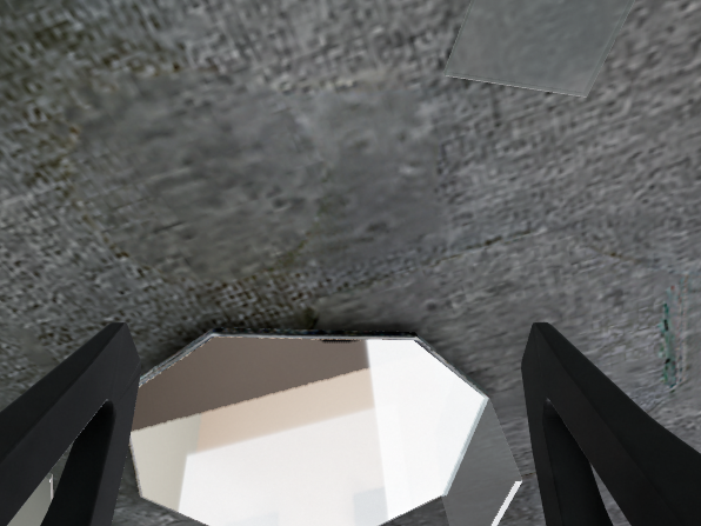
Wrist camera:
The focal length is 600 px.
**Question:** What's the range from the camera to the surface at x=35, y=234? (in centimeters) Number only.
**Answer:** 17.1

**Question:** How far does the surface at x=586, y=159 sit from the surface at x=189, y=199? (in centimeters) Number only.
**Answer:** 11.2

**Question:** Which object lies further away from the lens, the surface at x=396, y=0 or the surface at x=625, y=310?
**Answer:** surface at x=625, y=310

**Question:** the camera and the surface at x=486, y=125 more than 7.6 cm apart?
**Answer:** yes

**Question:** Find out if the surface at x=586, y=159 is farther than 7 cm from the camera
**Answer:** yes

